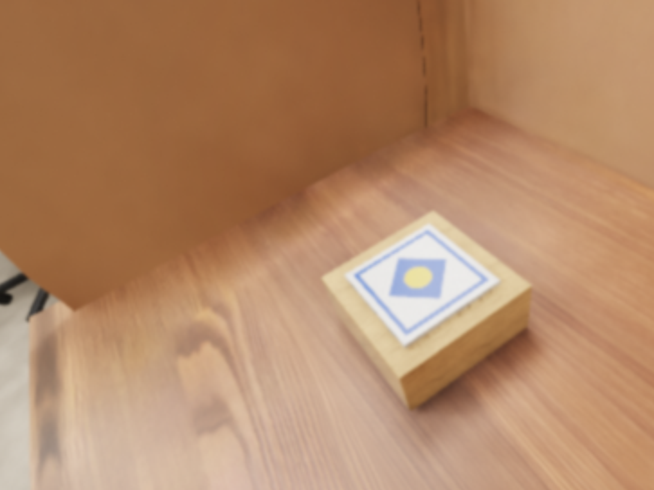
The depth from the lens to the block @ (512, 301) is 0.422 m.
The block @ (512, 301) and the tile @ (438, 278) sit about 0.078 m from each other.
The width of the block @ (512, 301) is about 0.171 m.
